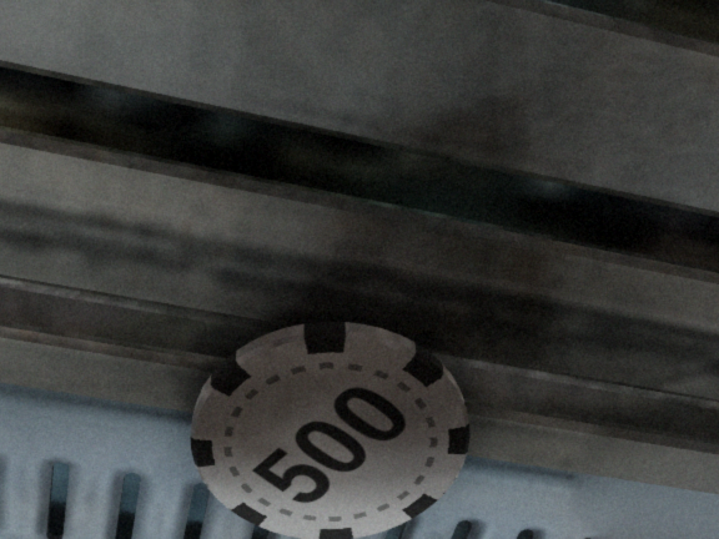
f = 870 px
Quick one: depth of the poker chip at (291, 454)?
0.124 m

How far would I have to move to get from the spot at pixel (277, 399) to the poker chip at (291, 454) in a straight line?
0.010 m

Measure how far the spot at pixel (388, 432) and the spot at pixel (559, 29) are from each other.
0.058 m

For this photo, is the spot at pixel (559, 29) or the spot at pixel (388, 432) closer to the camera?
The spot at pixel (559, 29)

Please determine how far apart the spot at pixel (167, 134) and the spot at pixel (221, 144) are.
0.007 m

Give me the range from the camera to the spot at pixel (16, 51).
0.101 m

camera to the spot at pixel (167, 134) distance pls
0.113 m

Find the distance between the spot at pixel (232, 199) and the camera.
0.112 m

